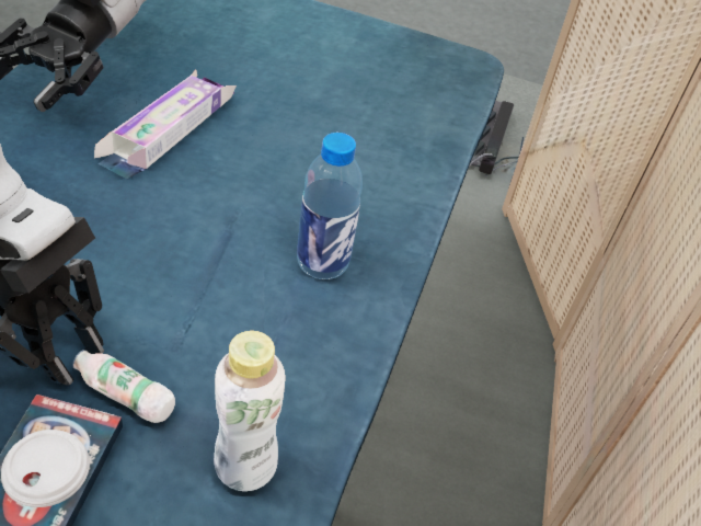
Answer this for the image: the clear bottle at [331, 250] closer to the camera than the white bottle at [234, 459]? Yes or no?
No.
Compute the depth of the point at [647, 504] in camera coordinates.
105.7 centimeters.
What is the distance between the camera and the point at [128, 93]?
127.3 centimeters.
Need the closer of the point at [641, 18] and the point at [294, 450] to the camera.
The point at [294, 450].
I want to know how far the point at [700, 363] is from the camera.
102.6 centimeters.
Could you estimate how far the point at [295, 124] is from the camera?
127.2 centimeters.
how far away is the point at [274, 23] from the camera in this shot
145.9 centimeters.
How far is the white bottle at [234, 459] away from the clear bottle at [331, 250]?
30.7 centimeters.
